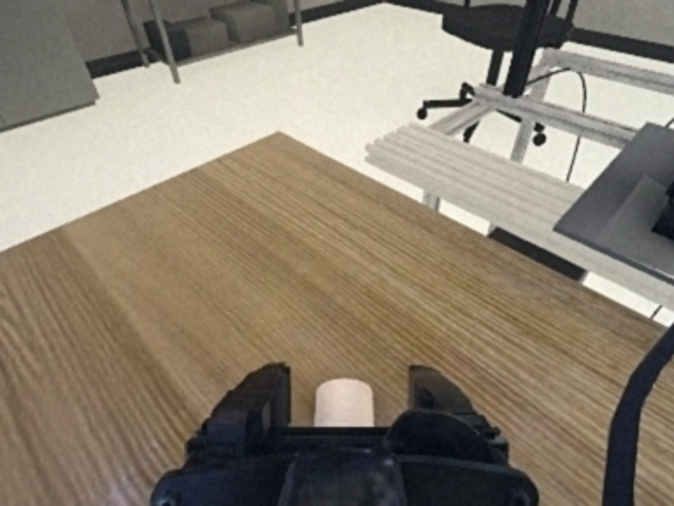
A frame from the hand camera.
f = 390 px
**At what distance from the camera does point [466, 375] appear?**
22 cm.

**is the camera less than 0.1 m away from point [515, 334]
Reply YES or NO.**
NO.

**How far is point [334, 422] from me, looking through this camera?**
18 cm.

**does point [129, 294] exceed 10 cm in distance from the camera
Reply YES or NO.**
YES.

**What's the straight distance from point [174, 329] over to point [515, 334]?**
22 cm.

